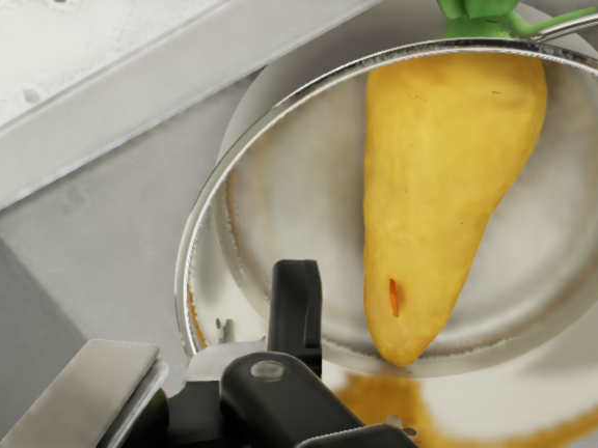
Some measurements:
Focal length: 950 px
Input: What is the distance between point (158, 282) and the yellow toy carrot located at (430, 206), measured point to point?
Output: approximately 3.8 in
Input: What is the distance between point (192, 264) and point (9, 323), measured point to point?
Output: approximately 3.2 in
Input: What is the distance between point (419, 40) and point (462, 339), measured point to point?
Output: approximately 5.0 in
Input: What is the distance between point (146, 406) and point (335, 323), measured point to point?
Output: approximately 7.4 in
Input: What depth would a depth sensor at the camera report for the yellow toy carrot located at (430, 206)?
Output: approximately 9.3 in
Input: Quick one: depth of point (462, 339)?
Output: approximately 11.7 in
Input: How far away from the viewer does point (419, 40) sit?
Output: approximately 7.9 in
